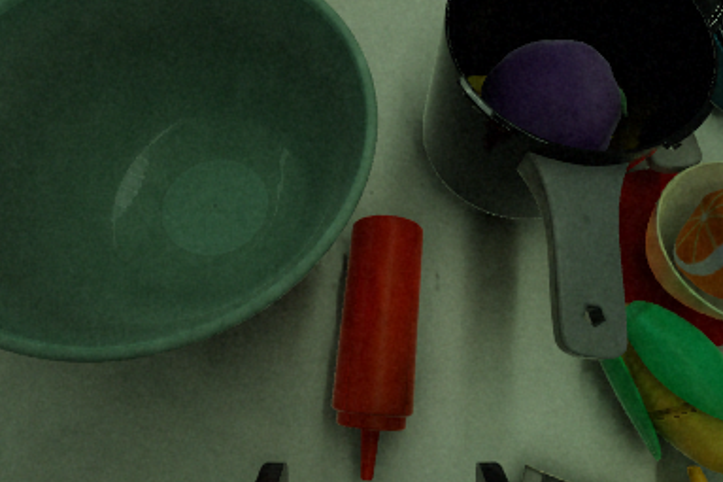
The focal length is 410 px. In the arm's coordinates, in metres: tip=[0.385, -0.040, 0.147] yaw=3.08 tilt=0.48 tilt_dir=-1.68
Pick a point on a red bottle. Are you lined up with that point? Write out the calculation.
Red bottle: pixel (370, 280)
Where the gripper would land: (376, 452)
Offset right in the image: about -0.003 m
Offset up in the image: about 0.071 m
Image right, in the arm's axes = (cos(yaw), sin(yaw)) = (cos(3.08), sin(3.08)) = (-0.998, 0.062)
Image up, in the arm's axes = (-sin(yaw), cos(yaw)) = (-0.062, -0.998)
Move = offset right * image right + offset up * image up = -0.003 * (-0.998, 0.062) + 0.071 * (-0.062, -0.998) = (-0.001, -0.071) m
Goal = tip + move = (0.385, -0.040) + (-0.001, -0.071) = (0.384, -0.111) m
Distance to move = sqrt((-0.001)^2 + (-0.071)^2) = 0.071 m
Lined up (within 0.02 m)? 0.071 >= 0.02, so no
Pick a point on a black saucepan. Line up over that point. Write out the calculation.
Black saucepan: pixel (663, 29)
Where the gripper would land: (376, 452)
Offset right in the image: about 0.132 m
Offset up in the image: about 0.183 m
Image right, in the arm's axes = (cos(yaw), sin(yaw)) = (cos(3.08), sin(3.08)) = (-0.998, 0.062)
Image up, in the arm's axes = (-sin(yaw), cos(yaw)) = (-0.062, -0.998)
Move = offset right * image right + offset up * image up = 0.132 * (-0.998, 0.062) + 0.183 * (-0.062, -0.998) = (-0.143, -0.174) m
Goal = tip + move = (0.385, -0.040) + (-0.143, -0.174) = (0.242, -0.214) m
Distance to move = sqrt((-0.143)^2 + (-0.174)^2) = 0.225 m
Lined up before the move (within 0.02 m)? 0.225 >= 0.02, so no
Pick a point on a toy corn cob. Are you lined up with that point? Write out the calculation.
Toy corn cob: pixel (684, 386)
Where the gripper would land: (376, 452)
Offset right in the image: about 0.123 m
Offset up in the image: about 0.027 m
Image right, in the arm's axes = (cos(yaw), sin(yaw)) = (cos(3.08), sin(3.08)) = (-0.998, 0.062)
Image up, in the arm's axes = (-sin(yaw), cos(yaw)) = (-0.062, -0.998)
Move = offset right * image right + offset up * image up = 0.123 * (-0.998, 0.062) + 0.027 * (-0.062, -0.998) = (-0.124, -0.019) m
Goal = tip + move = (0.385, -0.040) + (-0.124, -0.019) = (0.261, -0.059) m
Distance to move = sqrt((-0.124)^2 + (-0.019)^2) = 0.125 m
Lined up (within 0.02 m)? 0.125 >= 0.02, so no
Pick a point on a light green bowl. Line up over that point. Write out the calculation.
Light green bowl: pixel (82, 163)
Where the gripper would land: (376, 452)
Offset right in the image: about -0.143 m
Offset up in the image: about 0.128 m
Image right, in the arm's axes = (cos(yaw), sin(yaw)) = (cos(3.08), sin(3.08)) = (-0.998, 0.062)
Image up, in the arm's axes = (-sin(yaw), cos(yaw)) = (-0.062, -0.998)
Move = offset right * image right + offset up * image up = -0.143 * (-0.998, 0.062) + 0.128 * (-0.062, -0.998) = (0.135, -0.137) m
Goal = tip + move = (0.385, -0.040) + (0.135, -0.137) = (0.520, -0.177) m
Distance to move = sqrt(0.135^2 + (-0.137)^2) = 0.192 m
Lined up before the move (within 0.02 m)? 0.192 >= 0.02, so no
